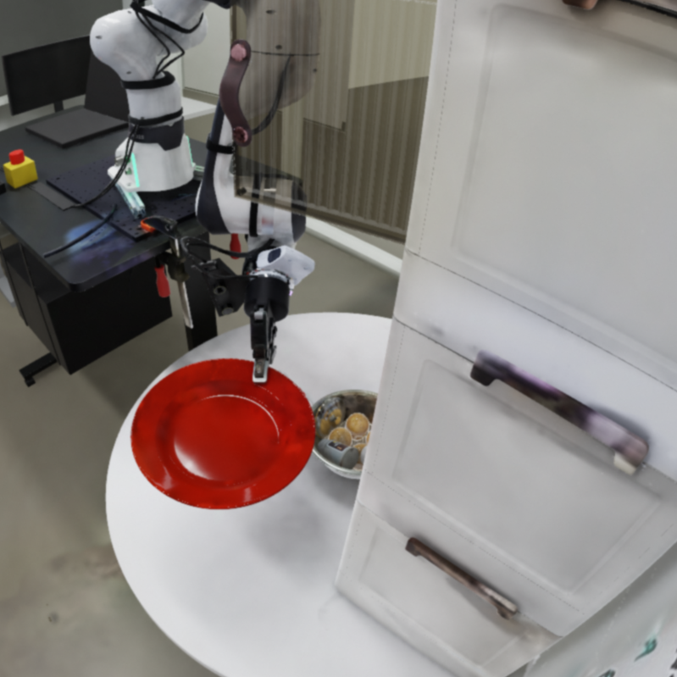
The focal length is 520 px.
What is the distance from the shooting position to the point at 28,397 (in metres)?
1.895

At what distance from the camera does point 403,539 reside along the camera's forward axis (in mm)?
558

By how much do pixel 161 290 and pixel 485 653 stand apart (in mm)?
893

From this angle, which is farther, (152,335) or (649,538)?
(152,335)

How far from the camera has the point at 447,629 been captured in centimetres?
60.0

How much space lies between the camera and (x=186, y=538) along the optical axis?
2.607 feet

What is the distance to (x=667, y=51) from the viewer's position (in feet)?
0.650

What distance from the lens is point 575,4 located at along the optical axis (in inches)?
8.26

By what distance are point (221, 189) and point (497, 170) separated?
1.855 ft

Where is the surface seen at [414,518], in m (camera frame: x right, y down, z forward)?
(0.083, 0.191, 0.526)

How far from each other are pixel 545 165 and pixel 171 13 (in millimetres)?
771

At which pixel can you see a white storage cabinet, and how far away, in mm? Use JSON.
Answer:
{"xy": [514, 442], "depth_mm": 392}

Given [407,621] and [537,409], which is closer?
[537,409]

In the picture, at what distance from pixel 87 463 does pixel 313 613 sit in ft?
4.334

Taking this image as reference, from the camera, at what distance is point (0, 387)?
191.4 cm

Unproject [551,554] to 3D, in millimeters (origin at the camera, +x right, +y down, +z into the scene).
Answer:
(197, 195, 419)

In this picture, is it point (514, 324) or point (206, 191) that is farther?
point (206, 191)

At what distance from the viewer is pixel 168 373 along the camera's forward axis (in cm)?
109.0

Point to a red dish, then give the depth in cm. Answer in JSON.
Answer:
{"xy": [191, 415], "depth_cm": 74.0}
